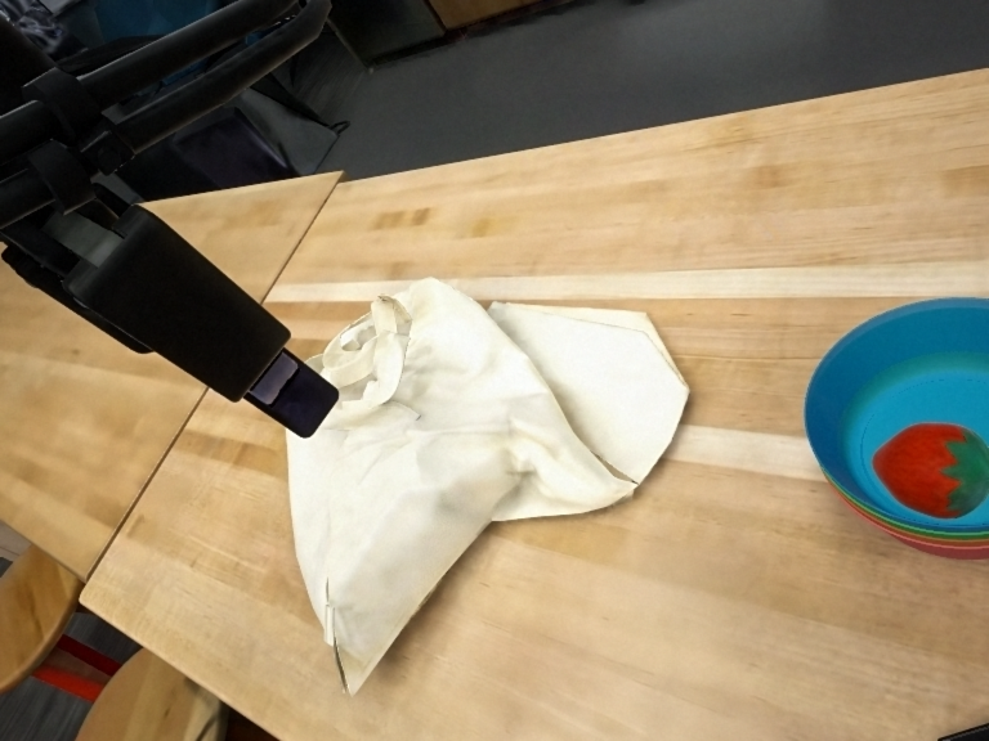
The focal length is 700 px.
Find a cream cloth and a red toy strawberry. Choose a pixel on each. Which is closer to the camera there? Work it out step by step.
Cream cloth: at (423, 452), depth ≈ 48.3 cm
Red toy strawberry: at (926, 454), depth ≈ 31.2 cm
Depths: 31.2 < 48.3
Closer to the camera: red toy strawberry
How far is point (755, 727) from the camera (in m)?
0.35
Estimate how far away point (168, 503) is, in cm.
75.3
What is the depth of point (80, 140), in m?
0.09
